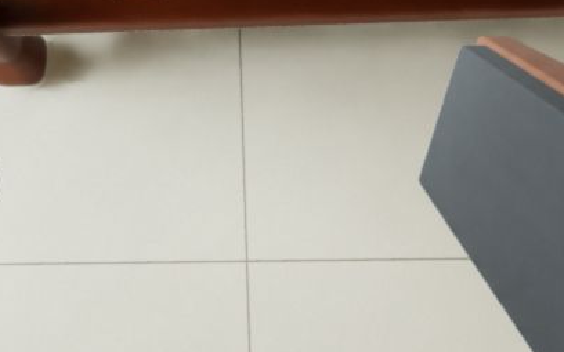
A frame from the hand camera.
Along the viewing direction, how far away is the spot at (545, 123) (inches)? Around 2 inches.
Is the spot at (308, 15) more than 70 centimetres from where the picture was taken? No.
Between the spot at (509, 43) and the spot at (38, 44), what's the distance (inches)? Around 27 inches.
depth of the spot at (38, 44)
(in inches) Around 23 inches.
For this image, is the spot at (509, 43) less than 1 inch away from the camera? No.
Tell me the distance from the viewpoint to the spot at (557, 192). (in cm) Around 5 centimetres.
